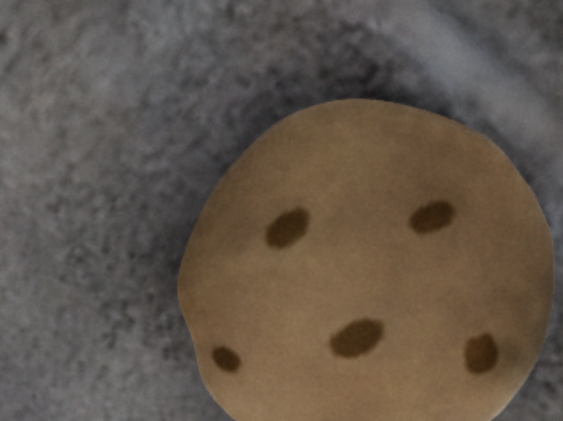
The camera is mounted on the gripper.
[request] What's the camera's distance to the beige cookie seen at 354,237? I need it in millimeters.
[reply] Close to 104 mm.
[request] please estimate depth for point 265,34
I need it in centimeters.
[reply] Point 265,34 sits about 12.7 cm away.
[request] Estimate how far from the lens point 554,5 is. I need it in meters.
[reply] 0.127 m.
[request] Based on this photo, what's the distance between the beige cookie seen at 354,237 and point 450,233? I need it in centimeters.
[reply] Looks like 1.2 cm.
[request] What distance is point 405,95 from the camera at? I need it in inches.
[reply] Roughly 5.1 in from the viewpoint.
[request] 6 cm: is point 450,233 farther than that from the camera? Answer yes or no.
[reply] Yes.
